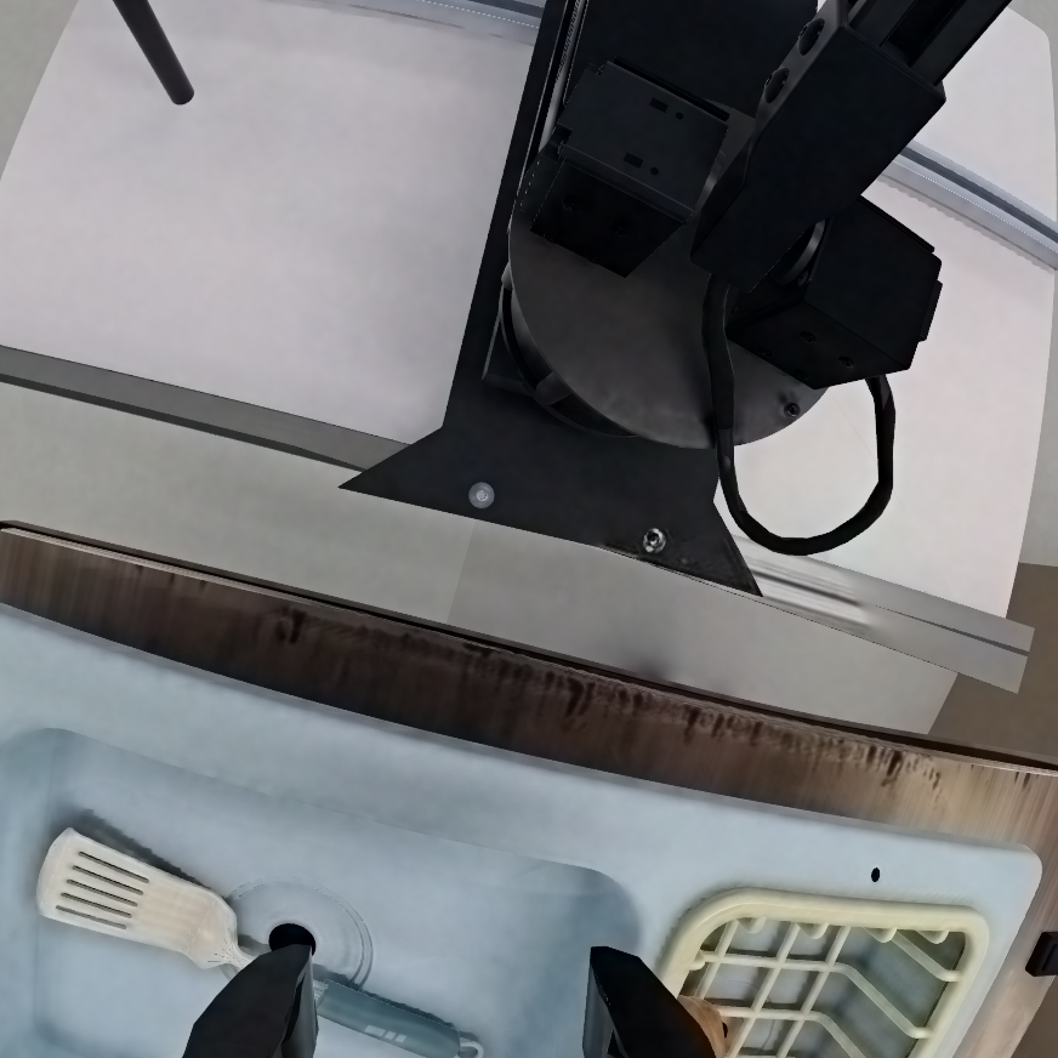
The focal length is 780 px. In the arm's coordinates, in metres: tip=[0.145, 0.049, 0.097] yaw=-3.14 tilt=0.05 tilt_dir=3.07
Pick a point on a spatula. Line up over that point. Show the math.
Spatula: at (188, 913)
Where the gripper would land: (434, 795)
Error right in the image ≈ -0.091 m
Error up in the image ≈ -0.051 m
Image right, in the arm's axes = (cos(yaw), sin(yaw)) = (cos(-3.14), sin(-3.14)) = (-1.000, -0.002)
Image up, in the arm's axes = (-sin(yaw), cos(yaw)) = (0.002, -1.000)
Move = error right * image right + error up * image up = -0.091 * (-1.000, -0.002) + (-0.051) * (0.002, -1.000) = (0.091, 0.051) m
New position = tip + move = (0.145, 0.049) + (0.091, 0.051) = (0.236, 0.100) m
Length of the move = sqrt(0.091^2 + 0.051^2) = 0.104 m
Already lined up (within 0.02 m)? 0.104 >= 0.02, so no
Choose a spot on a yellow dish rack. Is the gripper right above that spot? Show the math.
Yellow dish rack: at (908, 915)
Where the gripper would land: (434, 795)
Error right in the image ≈ 0.153 m
Error up in the image ≈ -0.032 m
Image right, in the arm's axes = (cos(yaw), sin(yaw)) = (cos(-3.14), sin(-3.14)) = (-1.000, -0.002)
Image up, in the arm's axes = (-sin(yaw), cos(yaw)) = (0.002, -1.000)
Move = error right * image right + error up * image up = 0.153 * (-1.000, -0.002) + (-0.032) * (0.002, -1.000) = (-0.153, 0.032) m
New position = tip + move = (0.145, 0.049) + (-0.153, 0.032) = (-0.008, 0.081) m
Length of the move = sqrt((-0.153)^2 + 0.032^2) = 0.156 m
Lined up (within 0.02 m)? 0.156 >= 0.02, so no
